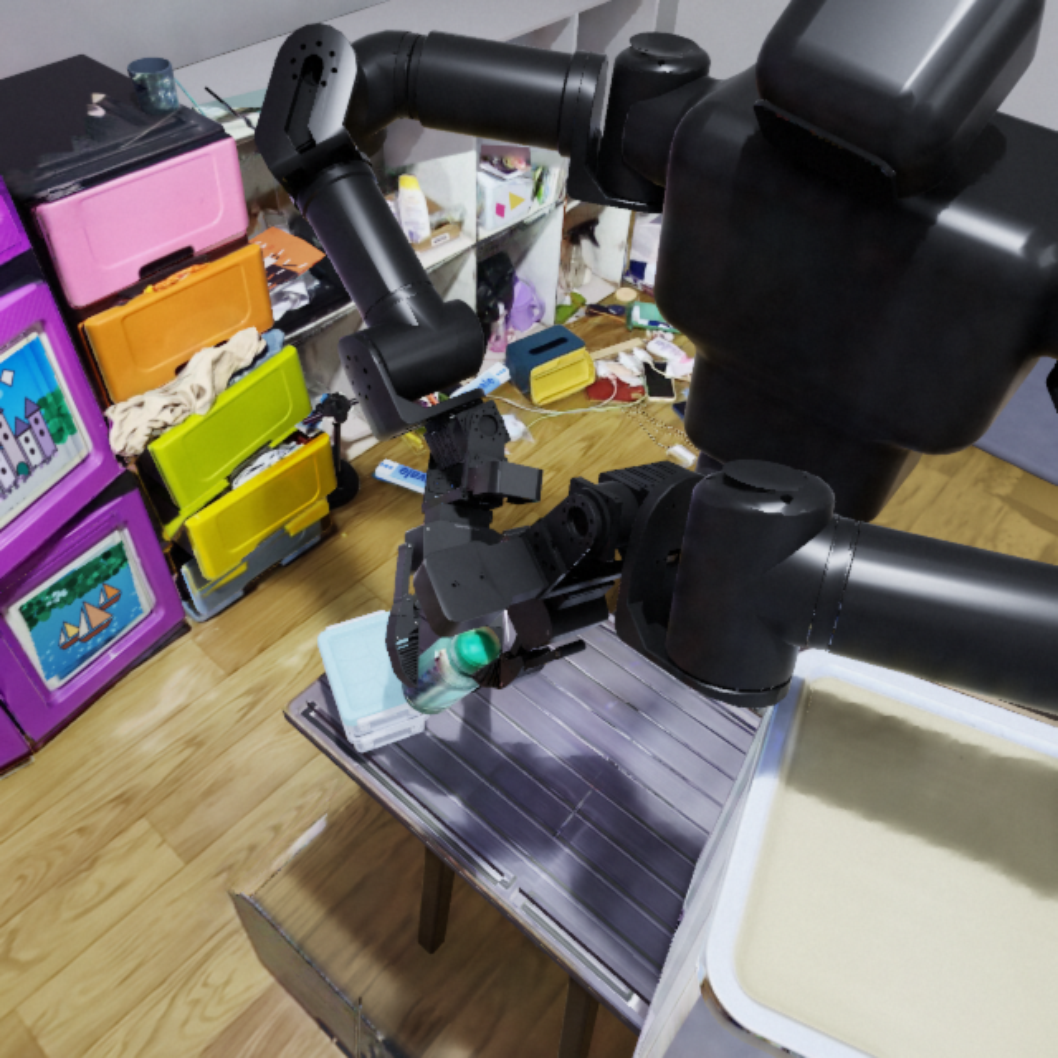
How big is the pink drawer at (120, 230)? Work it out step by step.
Real size ~ 31.3 cm
Edge pixels: (52, 258), (242, 182)
Size in pixels = sqrt((242 - 52)**2 + (258 - 182)**2) = 205 px
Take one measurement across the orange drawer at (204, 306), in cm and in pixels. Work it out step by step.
Real size ~ 31.0 cm
Edge pixels: (97, 360), (265, 276)
Size in pixels = sqrt((265 - 97)**2 + (360 - 276)**2) = 188 px
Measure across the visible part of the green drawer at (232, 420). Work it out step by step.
Real size ~ 32.3 cm
Edge pixels: (162, 484), (300, 361)
Size in pixels = sqrt((300 - 162)**2 + (484 - 361)**2) = 185 px
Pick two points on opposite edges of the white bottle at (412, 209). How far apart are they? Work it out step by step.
Real size ~ 14.5 cm
Edge pixels: (407, 173), (418, 242)
Size in pixels = sqrt((418 - 407)**2 + (242 - 173)**2) = 70 px
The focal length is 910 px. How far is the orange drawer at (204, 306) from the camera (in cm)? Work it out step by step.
Depth = focal length * real size / size in pixels = 910 * 31.0 / 188 = 150.1 cm
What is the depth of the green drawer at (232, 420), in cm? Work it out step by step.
Depth = focal length * real size / size in pixels = 910 * 32.3 / 185 = 158.9 cm
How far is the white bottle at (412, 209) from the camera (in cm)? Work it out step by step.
Depth = focal length * real size / size in pixels = 910 * 14.5 / 70 = 188.5 cm
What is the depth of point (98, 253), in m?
1.290
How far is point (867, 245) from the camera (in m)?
0.683
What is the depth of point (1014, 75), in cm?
59.8
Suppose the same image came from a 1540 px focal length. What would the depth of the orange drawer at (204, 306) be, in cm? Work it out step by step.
Depth = focal length * real size / size in pixels = 1540 * 31.0 / 188 = 253.9 cm
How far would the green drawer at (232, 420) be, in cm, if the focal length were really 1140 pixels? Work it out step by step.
Depth = focal length * real size / size in pixels = 1140 * 32.3 / 185 = 199.0 cm
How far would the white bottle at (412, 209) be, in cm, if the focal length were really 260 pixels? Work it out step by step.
Depth = focal length * real size / size in pixels = 260 * 14.5 / 70 = 53.9 cm
